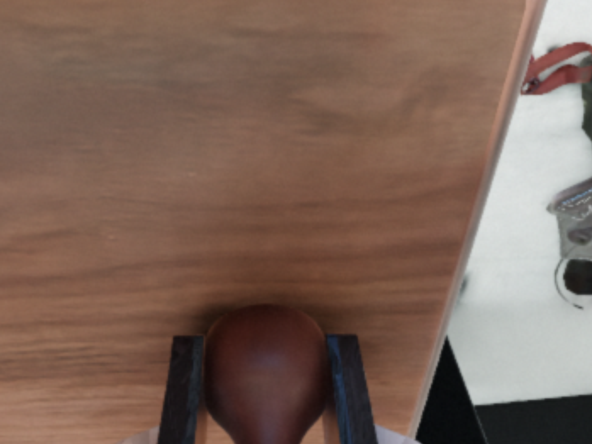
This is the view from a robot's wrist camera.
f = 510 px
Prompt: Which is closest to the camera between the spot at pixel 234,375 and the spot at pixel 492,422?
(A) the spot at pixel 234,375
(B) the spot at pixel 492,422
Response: A

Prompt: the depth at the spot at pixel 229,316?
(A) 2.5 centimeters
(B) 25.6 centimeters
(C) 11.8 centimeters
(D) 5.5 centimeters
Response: C

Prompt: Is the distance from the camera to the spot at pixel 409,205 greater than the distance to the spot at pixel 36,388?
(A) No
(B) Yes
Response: A

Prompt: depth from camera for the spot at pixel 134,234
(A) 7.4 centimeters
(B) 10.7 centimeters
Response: B

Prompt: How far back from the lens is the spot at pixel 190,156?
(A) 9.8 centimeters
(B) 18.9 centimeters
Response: A

